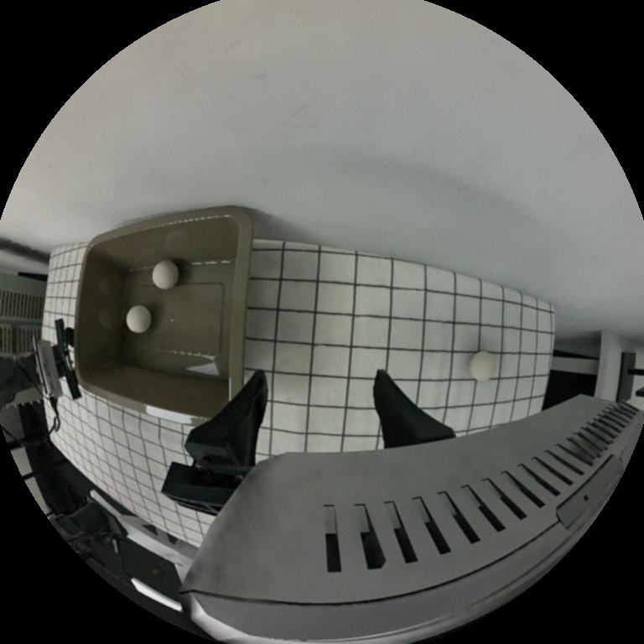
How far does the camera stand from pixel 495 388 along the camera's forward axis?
278 millimetres

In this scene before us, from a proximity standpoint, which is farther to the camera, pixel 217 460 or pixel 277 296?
pixel 277 296

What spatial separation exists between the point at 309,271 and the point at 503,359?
0.322m

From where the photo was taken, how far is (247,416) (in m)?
0.107

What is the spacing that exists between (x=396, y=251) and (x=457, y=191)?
0.140 m

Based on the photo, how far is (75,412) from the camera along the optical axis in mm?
291

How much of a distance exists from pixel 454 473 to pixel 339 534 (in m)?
0.015

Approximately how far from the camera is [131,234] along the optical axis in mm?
214

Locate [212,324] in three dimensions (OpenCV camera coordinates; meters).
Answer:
(-0.147, 0.003, 0.290)

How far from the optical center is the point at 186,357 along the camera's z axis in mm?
289

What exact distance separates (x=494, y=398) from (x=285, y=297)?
0.347m

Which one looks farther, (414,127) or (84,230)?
(84,230)

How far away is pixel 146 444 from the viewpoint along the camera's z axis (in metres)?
0.284

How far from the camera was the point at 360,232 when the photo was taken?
242 mm

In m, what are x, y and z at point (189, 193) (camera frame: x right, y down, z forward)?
(-0.134, -0.130, 0.184)

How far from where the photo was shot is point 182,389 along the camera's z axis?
0.245 metres

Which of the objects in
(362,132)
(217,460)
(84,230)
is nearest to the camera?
(217,460)

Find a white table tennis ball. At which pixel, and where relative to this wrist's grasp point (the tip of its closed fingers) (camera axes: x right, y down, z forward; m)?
(485, 366), offset (0.211, 0.019, 0.094)
